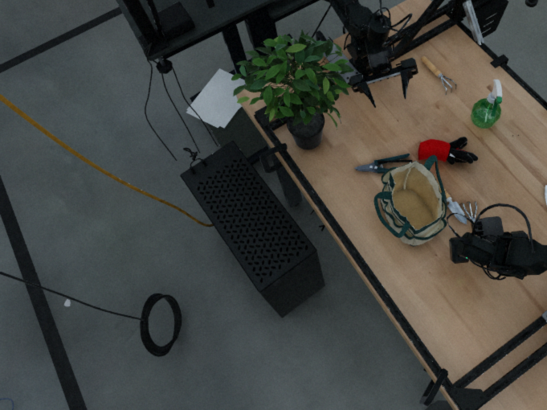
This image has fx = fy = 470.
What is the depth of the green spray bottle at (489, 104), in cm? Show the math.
Actual span ~ 6.9 cm
Endpoints: (482, 98), (501, 114)
Span in the image = sqrt((501 - 482)**2 + (114 - 98)**2) = 25 px
Depth = focal length * actual span / span in the image = 470 * 6.9 / 25 = 129.7 cm
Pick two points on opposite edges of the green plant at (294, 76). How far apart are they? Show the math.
Actual span ~ 24.8 cm
Endpoints: (256, 47), (338, 111)
Span in the image = sqrt((338 - 256)**2 + (111 - 47)**2) = 104 px
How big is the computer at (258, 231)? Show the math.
Actual span ~ 72.3 cm
Endpoints: (204, 159), (308, 298)
Span in the image = sqrt((308 - 204)**2 + (298 - 159)**2) = 174 px
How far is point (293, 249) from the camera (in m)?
1.622
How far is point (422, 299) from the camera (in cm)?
122.8
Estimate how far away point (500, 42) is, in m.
2.633
